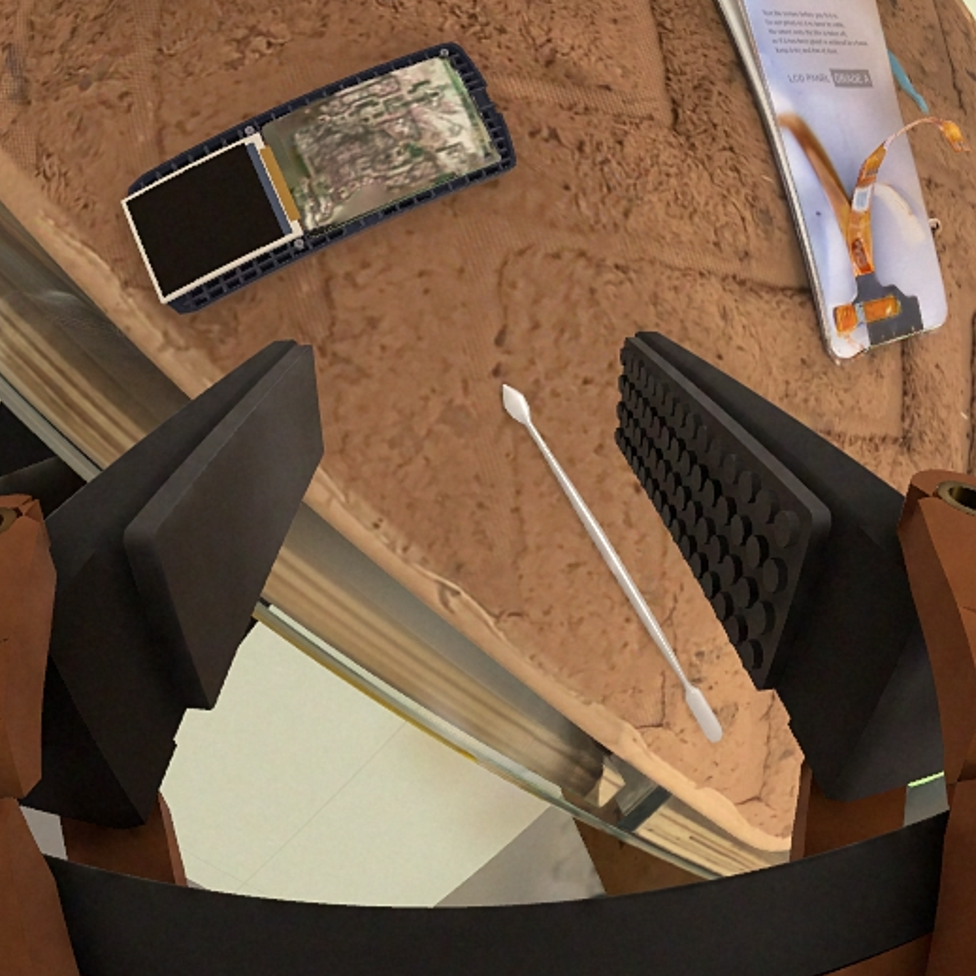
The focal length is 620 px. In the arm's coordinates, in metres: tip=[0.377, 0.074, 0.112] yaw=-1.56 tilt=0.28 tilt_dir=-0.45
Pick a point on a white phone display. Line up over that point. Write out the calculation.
White phone display: pixel (816, 29)
Where the gripper would land: (430, 375)
Offset right in the image: about 0.147 m
Offset up in the image: about 0.135 m
Image right, in the arm's axes = (cos(yaw), sin(yaw)) = (cos(-1.56), sin(-1.56)) = (0.011, -1.000)
Image up, in the arm's axes = (-sin(yaw), cos(yaw)) = (1.000, 0.011)
Move = offset right * image right + offset up * image up = 0.147 * (0.011, -1.000) + 0.135 * (1.000, 0.011) = (0.137, -0.146) m
Goal = tip + move = (0.377, 0.074) + (0.137, -0.146) = (0.514, -0.072) m
Length of the move = sqrt(0.137^2 + (-0.146)^2) = 0.200 m
Lined up already (within 0.02 m)? 0.200 >= 0.02, so no
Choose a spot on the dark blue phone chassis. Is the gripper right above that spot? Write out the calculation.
Dark blue phone chassis: pixel (245, 277)
Where the gripper would land: (430, 375)
Offset right in the image: about -0.054 m
Offset up in the image: about 0.032 m
Image right, in the arm's axes = (cos(yaw), sin(yaw)) = (cos(-1.56), sin(-1.56)) = (0.011, -1.000)
Image up, in the arm's axes = (-sin(yaw), cos(yaw)) = (1.000, 0.011)
Move = offset right * image right + offset up * image up = -0.054 * (0.011, -1.000) + 0.032 * (1.000, 0.011) = (0.031, 0.054) m
Goal = tip + move = (0.377, 0.074) + (0.031, 0.054) = (0.408, 0.128) m
Length of the move = sqrt(0.031^2 + 0.054^2) = 0.062 m
Lined up (within 0.02 m)? 0.062 >= 0.02, so no
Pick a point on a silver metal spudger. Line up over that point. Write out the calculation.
Silver metal spudger: pixel (713, 735)
Where the gripper would land: (430, 375)
Offset right in the image: about 0.108 m
Offset up in the image: about -0.145 m
Image right, in the arm's axes = (cos(yaw), sin(yaw)) = (cos(-1.56), sin(-1.56)) = (0.011, -1.000)
Image up, in the arm's axes = (-sin(yaw), cos(yaw)) = (1.000, 0.011)
Move = offset right * image right + offset up * image up = 0.108 * (0.011, -1.000) + (-0.145) * (1.000, 0.011) = (-0.144, -0.110) m
Goal = tip + move = (0.377, 0.074) + (-0.144, -0.110) = (0.233, -0.036) m
Length of the move = sqrt((-0.144)^2 + (-0.110)^2) = 0.181 m
Lined up already (within 0.02 m)? 0.181 >= 0.02, so no
